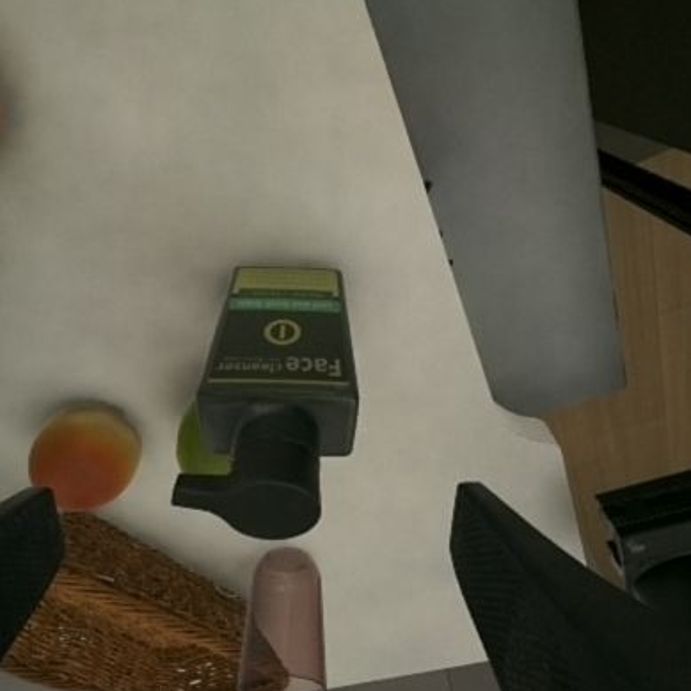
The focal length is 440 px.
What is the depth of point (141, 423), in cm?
31.3
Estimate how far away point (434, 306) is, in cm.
25.9
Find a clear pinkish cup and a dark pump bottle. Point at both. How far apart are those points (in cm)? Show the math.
Clear pinkish cup: at (288, 638), depth ≈ 33.6 cm
Dark pump bottle: at (288, 343), depth ≈ 18.4 cm
Offset across the image ≈ 22.9 cm
Depth offset = 33.6 − 18.4 = 15.2 cm
Total distance = √(offset across the image² + depth offset²) = √(22.9² + 15.2²) = 27.5 cm
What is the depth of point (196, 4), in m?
0.18
